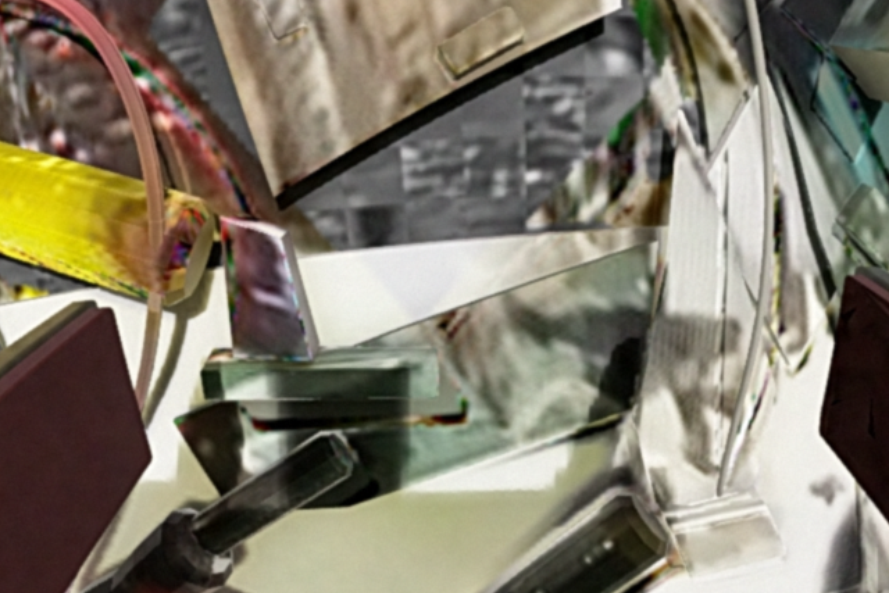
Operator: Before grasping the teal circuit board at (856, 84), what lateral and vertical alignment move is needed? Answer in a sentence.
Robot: In its own frame, the gripper should go toward the teal circuit board at (856, 84) by 83mm right and 37mm up.
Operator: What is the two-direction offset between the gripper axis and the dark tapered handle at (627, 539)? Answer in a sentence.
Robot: The in-plane displacement from the gripper axis to the dark tapered handle at (627, 539) amounts to 38mm right and 74mm down.
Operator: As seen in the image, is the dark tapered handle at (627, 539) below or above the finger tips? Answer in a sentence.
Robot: In the image, the dark tapered handle at (627, 539) is below the finger tips.
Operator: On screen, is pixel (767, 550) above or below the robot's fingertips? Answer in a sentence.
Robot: Pixel (767, 550) appears below the robot's fingertips in the 2D image.
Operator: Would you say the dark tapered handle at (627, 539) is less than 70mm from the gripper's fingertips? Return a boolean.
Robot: false
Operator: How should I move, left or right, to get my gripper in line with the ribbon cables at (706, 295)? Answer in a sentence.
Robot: To grasp the ribbon cables at (706, 295), the jaws have to slide right.
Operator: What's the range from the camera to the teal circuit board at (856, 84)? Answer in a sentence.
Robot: Looking through the camera, the teal circuit board at (856, 84) is about 122mm away.
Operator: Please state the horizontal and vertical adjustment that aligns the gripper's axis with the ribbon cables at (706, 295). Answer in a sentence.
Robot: The in-plane displacement from the gripper axis to the ribbon cables at (706, 295) amounts to 52mm right and 15mm down.
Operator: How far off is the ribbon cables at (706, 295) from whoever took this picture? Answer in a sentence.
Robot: The depth of the ribbon cables at (706, 295) is 147mm.
